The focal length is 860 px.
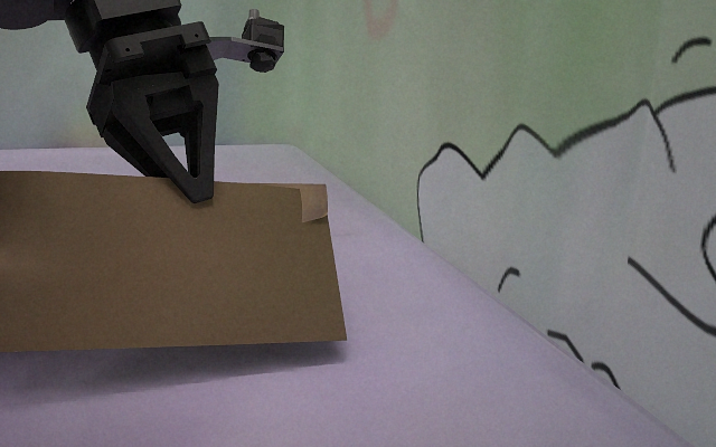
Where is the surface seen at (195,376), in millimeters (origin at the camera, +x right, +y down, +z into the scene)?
(-100, 94, 530)

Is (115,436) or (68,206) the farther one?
(68,206)

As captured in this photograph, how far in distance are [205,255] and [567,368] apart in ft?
0.835

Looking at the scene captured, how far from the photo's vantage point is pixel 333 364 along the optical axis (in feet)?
1.835

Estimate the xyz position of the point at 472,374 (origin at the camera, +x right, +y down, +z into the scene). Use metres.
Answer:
(0.075, 0.099, 0.564)

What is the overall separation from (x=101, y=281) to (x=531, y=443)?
26.7 cm

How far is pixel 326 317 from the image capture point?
0.561m

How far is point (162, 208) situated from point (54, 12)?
0.159 m

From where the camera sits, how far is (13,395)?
0.491 metres

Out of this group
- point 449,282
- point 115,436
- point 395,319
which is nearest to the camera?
point 115,436

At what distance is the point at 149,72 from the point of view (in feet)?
1.867

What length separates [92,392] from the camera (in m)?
0.501

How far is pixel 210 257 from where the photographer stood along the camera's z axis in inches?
21.28

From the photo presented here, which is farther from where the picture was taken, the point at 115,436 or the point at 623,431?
the point at 623,431

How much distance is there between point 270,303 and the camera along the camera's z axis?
54.7 centimetres

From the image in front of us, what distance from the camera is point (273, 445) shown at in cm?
47.0

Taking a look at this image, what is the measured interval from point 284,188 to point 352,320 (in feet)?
0.364

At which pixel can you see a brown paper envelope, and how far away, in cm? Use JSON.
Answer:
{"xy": [265, 268], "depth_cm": 55.5}
